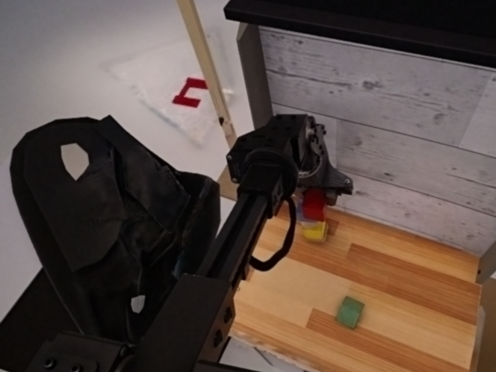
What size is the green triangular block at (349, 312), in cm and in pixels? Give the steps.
True size ≈ 4.0 cm
Endpoints: (344, 324), (355, 299)
Size in pixels = √((355 - 344)² + (324 - 299)²) = 27 px
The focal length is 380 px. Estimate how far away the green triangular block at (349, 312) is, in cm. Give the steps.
Depth = focal length × true size / size in pixels = 380 × 4.0 / 27 = 56.3 cm
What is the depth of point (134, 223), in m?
0.69
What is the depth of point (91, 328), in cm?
60.8
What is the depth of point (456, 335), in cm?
52.9
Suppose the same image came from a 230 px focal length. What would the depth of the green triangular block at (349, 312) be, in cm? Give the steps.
Depth = focal length × true size / size in pixels = 230 × 4.0 / 27 = 34.1 cm
